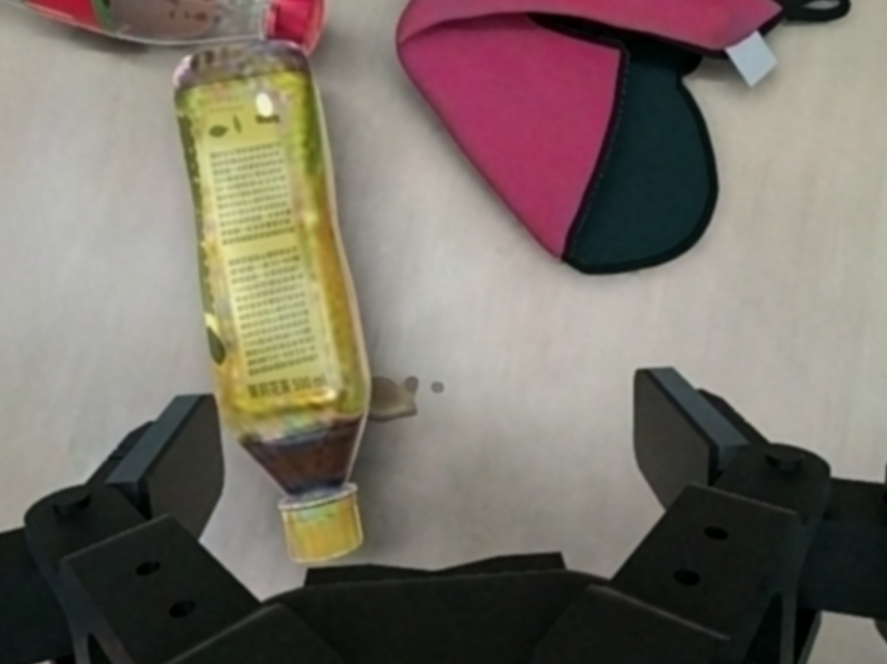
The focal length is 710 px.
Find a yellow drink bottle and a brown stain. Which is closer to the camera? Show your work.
Yellow drink bottle: at (263, 269), depth: about 27.5 cm
Brown stain: at (402, 406), depth: about 32.3 cm
Compare the depths: 27.5 < 32.3
Closer to the camera: yellow drink bottle
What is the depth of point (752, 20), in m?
0.345
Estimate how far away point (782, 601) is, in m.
0.079
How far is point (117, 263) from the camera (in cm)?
33.2
